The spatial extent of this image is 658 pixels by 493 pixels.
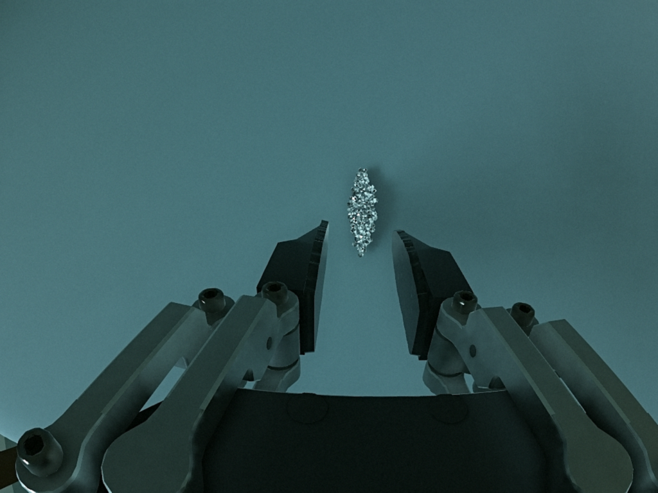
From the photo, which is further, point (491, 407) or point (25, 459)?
point (491, 407)

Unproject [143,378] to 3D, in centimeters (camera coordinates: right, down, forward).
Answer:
(-2.6, 1.9, 4.0)

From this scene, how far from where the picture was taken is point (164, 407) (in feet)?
0.11

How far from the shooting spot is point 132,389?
0.122 feet

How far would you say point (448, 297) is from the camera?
0.245 ft

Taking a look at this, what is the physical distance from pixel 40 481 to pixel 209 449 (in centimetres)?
2.2

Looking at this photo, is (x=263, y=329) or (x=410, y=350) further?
(x=410, y=350)

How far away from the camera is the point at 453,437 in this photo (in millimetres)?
38

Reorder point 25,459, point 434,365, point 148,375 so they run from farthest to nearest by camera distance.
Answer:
1. point 434,365
2. point 148,375
3. point 25,459

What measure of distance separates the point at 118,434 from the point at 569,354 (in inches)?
2.70

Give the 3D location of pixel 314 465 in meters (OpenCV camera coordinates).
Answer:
(-0.002, 0.027, 0.035)

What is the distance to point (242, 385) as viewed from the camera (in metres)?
0.07

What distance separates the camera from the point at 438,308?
2.99 inches

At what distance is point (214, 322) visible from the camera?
0.202 feet

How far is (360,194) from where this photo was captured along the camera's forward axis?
15.9 centimetres

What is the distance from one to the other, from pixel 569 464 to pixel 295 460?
3.3cm

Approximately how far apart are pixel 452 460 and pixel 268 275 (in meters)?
0.06

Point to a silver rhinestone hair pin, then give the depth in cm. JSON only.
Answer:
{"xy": [361, 222], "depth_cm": 15.6}
